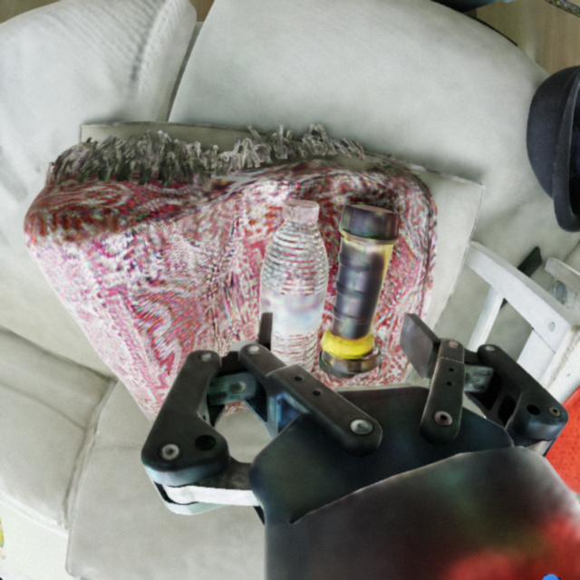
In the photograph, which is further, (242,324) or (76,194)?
(242,324)

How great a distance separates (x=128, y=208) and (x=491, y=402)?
238 millimetres

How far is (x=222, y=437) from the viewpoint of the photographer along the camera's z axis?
7.2 centimetres

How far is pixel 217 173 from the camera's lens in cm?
22.8

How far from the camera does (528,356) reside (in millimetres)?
221

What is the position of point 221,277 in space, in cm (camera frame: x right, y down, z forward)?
(-6.7, -1.2, 28.0)

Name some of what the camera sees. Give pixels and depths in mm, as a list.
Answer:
- red patterned folded cloth (165, 292): 220 mm

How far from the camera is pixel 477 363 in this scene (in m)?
0.111

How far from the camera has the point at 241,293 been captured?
304mm

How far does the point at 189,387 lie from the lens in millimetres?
90

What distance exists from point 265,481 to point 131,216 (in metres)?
0.174

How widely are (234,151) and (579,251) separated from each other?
2.043 feet

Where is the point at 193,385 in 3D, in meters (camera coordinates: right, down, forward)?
(-0.032, 0.032, 0.091)

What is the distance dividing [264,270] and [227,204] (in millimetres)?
64

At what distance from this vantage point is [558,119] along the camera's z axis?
0.596 feet

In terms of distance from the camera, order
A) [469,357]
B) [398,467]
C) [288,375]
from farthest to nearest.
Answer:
[469,357] → [288,375] → [398,467]

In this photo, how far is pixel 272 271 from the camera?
240mm

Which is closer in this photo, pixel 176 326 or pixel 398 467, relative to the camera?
pixel 398 467
